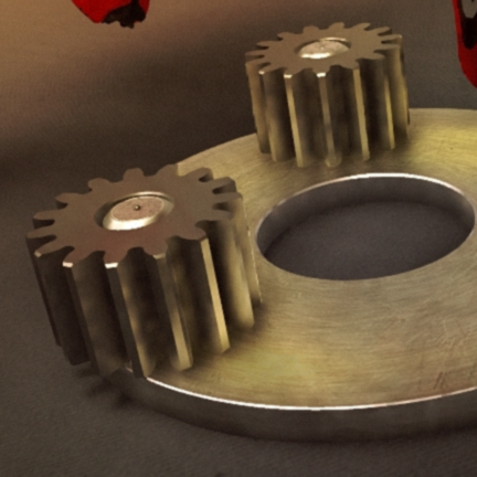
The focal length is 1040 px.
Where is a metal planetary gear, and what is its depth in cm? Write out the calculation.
Pixel: (129, 286)
Opposite edges: (41, 291), (252, 250)
Size in pixels = sqrt((252 - 41)^2 + (291 - 250)^2) = 215 px
True size ≈ 4.1 cm
Depth = focal length * true size / size in pixels = 1040 * 4.1 / 215 = 19.8 cm
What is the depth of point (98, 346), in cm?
19.6
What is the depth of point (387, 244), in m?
0.247
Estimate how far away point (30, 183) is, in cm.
30.6
